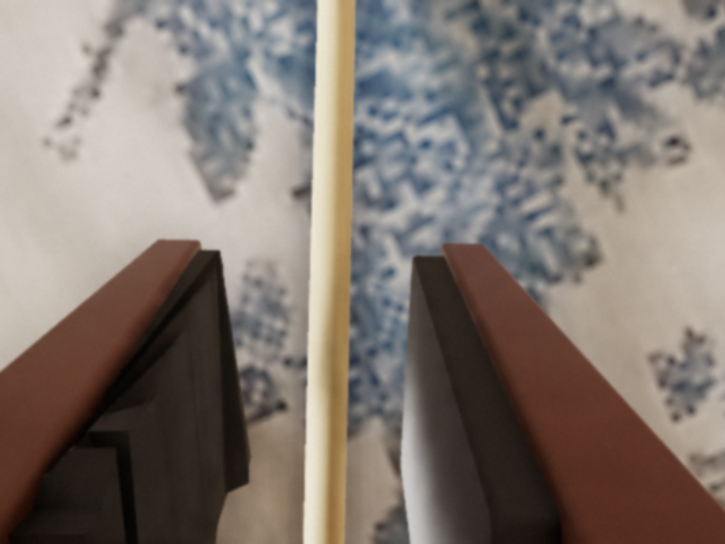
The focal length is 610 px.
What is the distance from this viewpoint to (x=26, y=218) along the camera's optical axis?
8.4cm

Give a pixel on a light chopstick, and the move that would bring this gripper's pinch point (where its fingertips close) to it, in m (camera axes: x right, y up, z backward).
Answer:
(324,397), offset (0.000, -0.005, -0.009)

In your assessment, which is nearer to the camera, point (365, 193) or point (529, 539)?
point (529, 539)

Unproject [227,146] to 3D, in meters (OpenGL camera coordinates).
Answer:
(-0.018, 0.017, -0.082)

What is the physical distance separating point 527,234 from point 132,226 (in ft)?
0.181

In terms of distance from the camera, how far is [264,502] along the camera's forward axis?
0.091m

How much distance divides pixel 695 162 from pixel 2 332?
0.101 m

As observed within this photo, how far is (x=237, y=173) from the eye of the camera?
0.272 feet

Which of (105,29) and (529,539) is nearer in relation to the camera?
(529,539)

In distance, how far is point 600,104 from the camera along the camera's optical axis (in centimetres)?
8.3

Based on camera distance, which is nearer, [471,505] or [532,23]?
[471,505]

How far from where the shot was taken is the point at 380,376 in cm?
8.9

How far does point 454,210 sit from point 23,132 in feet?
0.196

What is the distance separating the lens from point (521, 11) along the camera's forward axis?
3.17 inches

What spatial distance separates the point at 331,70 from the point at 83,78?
35 mm

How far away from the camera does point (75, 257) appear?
0.279ft

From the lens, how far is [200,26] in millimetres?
80

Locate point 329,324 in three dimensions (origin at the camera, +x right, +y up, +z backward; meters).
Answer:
(-0.004, -0.006, -0.072)
